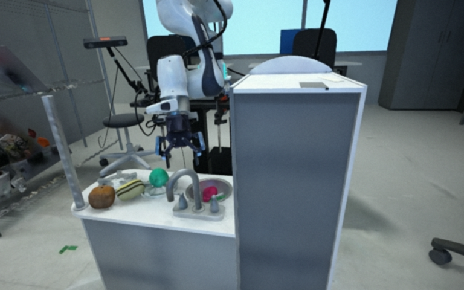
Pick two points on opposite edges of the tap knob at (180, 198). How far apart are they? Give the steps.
Physical size ~ 5.4 cm
Opposite edges: (179, 192), (184, 209)
Apparent size = sqrt((184 - 179)**2 + (209 - 192)**2) = 18 px
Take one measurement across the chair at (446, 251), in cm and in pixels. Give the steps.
Physical size ~ 10.5 cm
Opposite edges: (443, 264), (449, 240)
Apparent size = sqrt((449 - 443)**2 + (264 - 240)**2) = 25 px
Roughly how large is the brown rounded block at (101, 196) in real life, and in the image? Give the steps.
Physical size ~ 7.4 cm
Opposite edges: (101, 186), (101, 208)
Apparent size = 208 - 186 = 22 px
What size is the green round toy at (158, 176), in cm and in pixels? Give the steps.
Physical size ~ 6.2 cm
Opposite edges: (151, 184), (164, 171)
Apparent size = sqrt((164 - 151)**2 + (184 - 171)**2) = 18 px
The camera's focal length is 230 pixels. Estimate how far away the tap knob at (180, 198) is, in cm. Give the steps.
Distance = focal length * physical size / apparent size = 230 * 5.4 / 18 = 69.0 cm
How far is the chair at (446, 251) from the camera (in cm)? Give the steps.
Distance = focal length * physical size / apparent size = 230 * 10.5 / 25 = 96.6 cm
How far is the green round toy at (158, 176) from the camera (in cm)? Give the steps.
Distance = focal length * physical size / apparent size = 230 * 6.2 / 18 = 79.2 cm
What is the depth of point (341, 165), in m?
0.490
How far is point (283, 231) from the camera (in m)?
0.585
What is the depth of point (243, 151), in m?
0.521
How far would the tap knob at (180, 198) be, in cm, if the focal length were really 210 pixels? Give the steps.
Distance = focal length * physical size / apparent size = 210 * 5.4 / 18 = 63.0 cm
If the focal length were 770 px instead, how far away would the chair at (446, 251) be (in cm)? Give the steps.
Distance = focal length * physical size / apparent size = 770 * 10.5 / 25 = 323.4 cm
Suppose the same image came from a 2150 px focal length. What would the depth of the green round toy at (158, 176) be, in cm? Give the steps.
Distance = focal length * physical size / apparent size = 2150 * 6.2 / 18 = 740.6 cm
